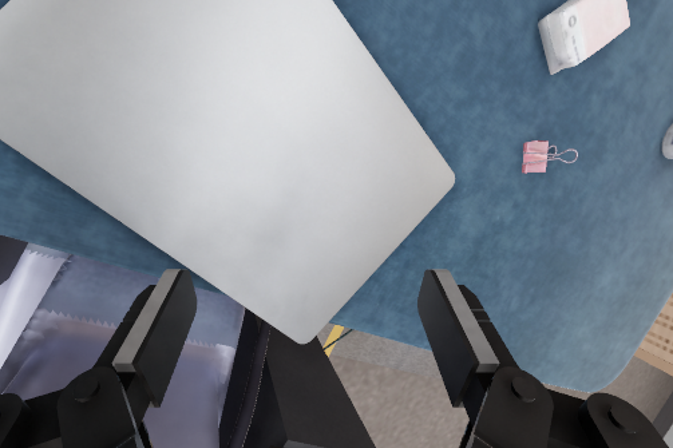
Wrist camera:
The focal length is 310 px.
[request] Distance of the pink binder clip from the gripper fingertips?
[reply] ~12.5 in
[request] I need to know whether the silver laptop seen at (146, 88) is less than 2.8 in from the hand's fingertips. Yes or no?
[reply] no
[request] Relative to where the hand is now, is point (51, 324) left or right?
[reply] left
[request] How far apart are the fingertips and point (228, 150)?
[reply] ~5.2 in
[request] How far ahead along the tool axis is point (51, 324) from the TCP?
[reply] ~5.7 in
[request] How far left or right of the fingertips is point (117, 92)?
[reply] 4.6 in to the left
